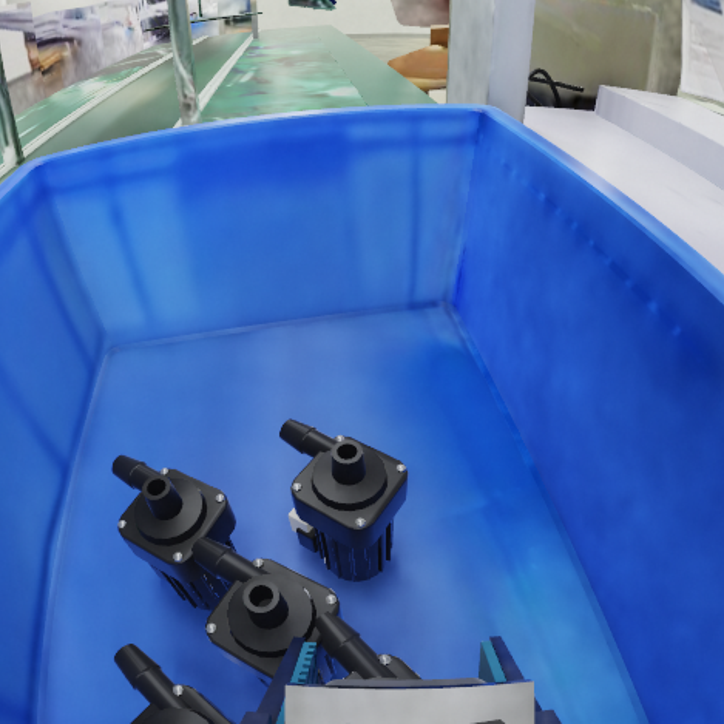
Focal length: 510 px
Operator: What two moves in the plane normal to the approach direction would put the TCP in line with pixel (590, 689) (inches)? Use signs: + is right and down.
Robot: (4, 2)
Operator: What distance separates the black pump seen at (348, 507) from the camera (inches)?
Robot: 8
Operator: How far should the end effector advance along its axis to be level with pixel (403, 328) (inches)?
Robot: 10
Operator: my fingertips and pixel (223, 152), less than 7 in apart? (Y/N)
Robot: N
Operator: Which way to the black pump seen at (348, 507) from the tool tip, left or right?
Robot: left
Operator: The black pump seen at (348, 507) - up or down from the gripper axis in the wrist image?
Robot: up
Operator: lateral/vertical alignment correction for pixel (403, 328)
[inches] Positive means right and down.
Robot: (0, -5)
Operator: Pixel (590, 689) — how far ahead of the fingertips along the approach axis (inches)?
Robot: 2
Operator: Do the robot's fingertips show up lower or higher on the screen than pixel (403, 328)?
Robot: lower
